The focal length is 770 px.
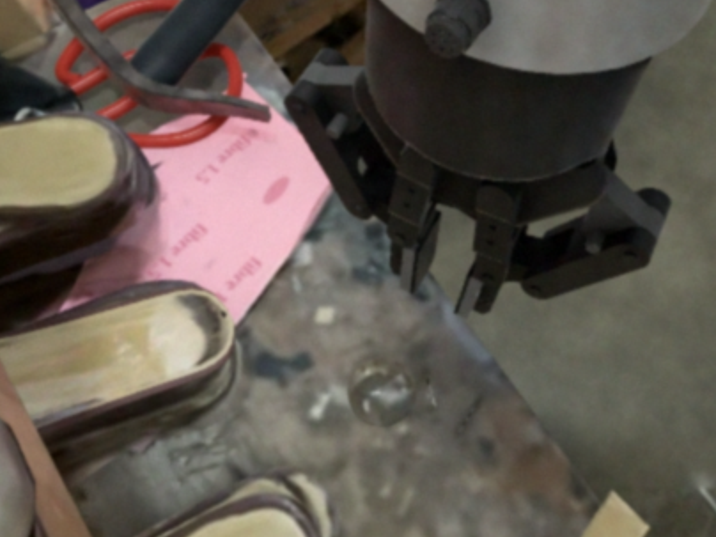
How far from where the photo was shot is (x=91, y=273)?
449 millimetres

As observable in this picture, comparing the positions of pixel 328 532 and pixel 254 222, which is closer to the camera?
pixel 328 532

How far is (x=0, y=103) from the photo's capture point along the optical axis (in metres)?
0.487

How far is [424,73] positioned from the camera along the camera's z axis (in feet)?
0.593

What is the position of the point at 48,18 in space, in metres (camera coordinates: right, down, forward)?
(-0.190, -0.154, 0.510)

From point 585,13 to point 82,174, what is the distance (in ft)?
0.991

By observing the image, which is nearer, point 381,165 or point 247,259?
point 381,165

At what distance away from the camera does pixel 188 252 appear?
18.00 inches

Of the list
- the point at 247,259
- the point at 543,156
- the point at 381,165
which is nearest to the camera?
the point at 543,156

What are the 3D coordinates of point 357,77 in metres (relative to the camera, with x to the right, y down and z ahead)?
(0.000, -0.058, 0.240)

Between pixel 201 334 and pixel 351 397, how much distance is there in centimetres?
8.9

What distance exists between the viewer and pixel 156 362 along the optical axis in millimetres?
387

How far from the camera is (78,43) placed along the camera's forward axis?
51.2 cm

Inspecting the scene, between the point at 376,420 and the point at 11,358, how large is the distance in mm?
182

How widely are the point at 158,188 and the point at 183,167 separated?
0.075 ft

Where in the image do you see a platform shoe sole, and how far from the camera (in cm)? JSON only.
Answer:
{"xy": [73, 348], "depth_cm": 38.9}

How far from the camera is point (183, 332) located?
0.393 meters

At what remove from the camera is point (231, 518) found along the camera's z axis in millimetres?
371
